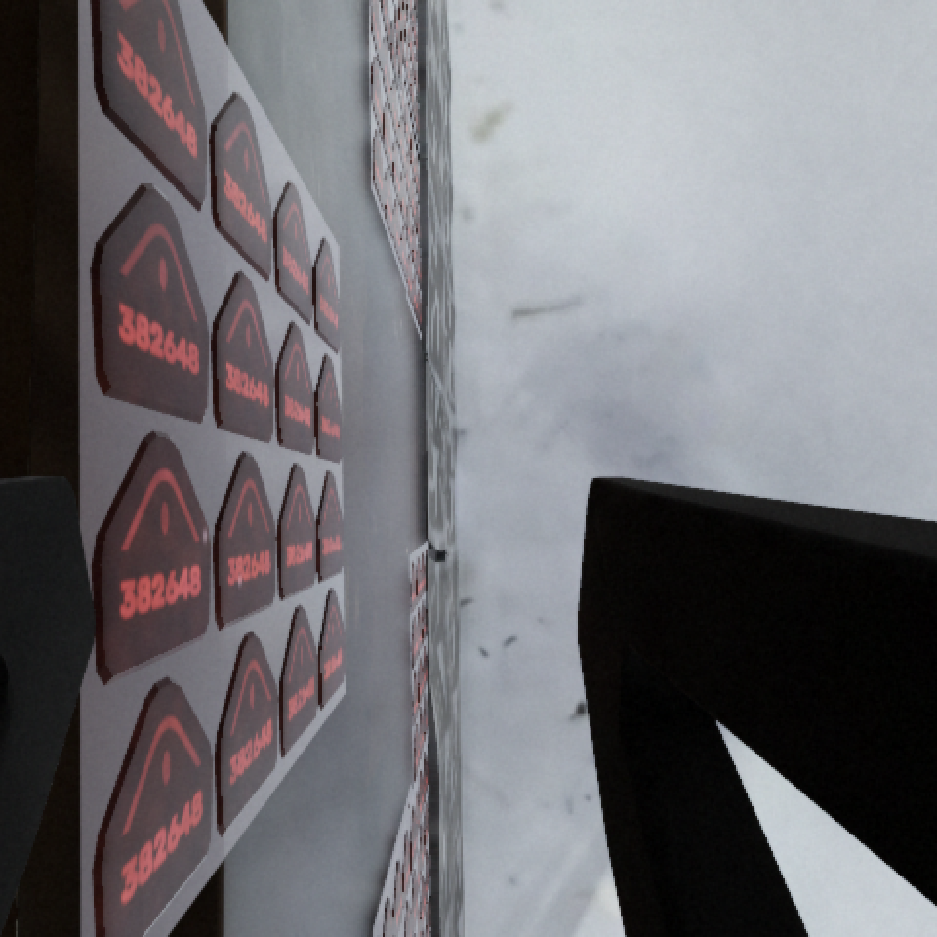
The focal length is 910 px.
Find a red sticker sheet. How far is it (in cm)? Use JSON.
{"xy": [176, 157], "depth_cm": 11.5}
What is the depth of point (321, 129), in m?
0.24
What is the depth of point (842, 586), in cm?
3.0
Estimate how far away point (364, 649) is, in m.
0.30
